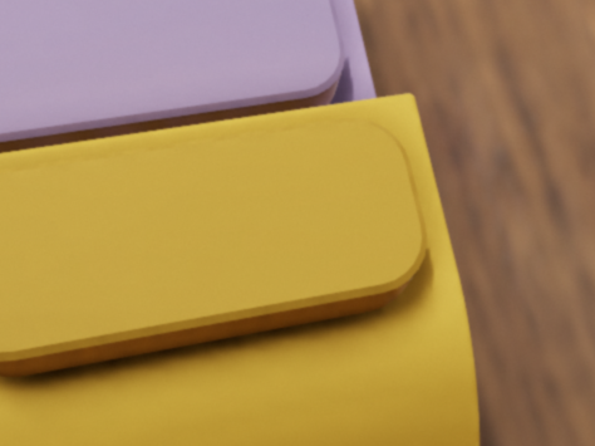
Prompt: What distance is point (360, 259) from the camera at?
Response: 0.072m

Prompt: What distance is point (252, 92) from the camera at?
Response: 0.084m

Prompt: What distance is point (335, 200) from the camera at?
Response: 0.073m

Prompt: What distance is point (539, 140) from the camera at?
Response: 0.123m

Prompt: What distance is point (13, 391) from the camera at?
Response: 0.073m

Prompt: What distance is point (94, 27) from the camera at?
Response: 0.085m

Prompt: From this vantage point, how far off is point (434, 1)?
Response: 0.126m

